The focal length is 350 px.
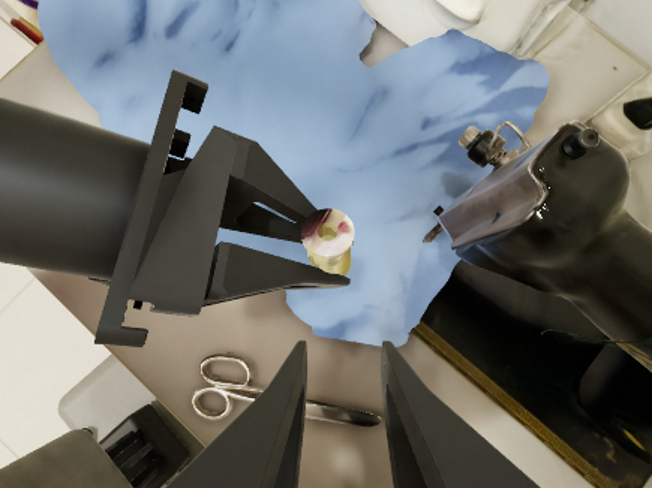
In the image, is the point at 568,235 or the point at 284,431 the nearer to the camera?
the point at 284,431

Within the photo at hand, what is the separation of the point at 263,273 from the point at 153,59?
298 millimetres

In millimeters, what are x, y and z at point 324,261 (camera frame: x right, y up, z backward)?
(-1, -7, -150)

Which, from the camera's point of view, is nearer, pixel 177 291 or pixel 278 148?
pixel 177 291

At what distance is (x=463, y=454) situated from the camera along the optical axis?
0.070m

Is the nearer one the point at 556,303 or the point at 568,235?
the point at 568,235

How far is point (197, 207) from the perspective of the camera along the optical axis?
0.415 ft

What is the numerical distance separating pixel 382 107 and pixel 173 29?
205 mm

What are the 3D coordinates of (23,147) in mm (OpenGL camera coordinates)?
(-91, 29, -108)

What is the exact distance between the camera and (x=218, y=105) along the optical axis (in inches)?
13.12

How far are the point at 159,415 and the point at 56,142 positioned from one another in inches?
35.14

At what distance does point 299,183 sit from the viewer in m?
0.343

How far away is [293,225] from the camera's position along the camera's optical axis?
18.8 centimetres

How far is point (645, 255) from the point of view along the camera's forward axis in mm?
168

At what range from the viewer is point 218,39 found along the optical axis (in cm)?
32.7

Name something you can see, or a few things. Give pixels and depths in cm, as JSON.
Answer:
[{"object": "steel scissors", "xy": [239, 389], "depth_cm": 33.4}, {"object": "black sewing machine", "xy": [606, 386], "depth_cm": 31.1}, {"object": "yellow thread spool", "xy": [330, 256], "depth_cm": 14.0}]

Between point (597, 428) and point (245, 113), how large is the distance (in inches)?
17.63

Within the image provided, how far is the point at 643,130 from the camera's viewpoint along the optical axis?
0.334m
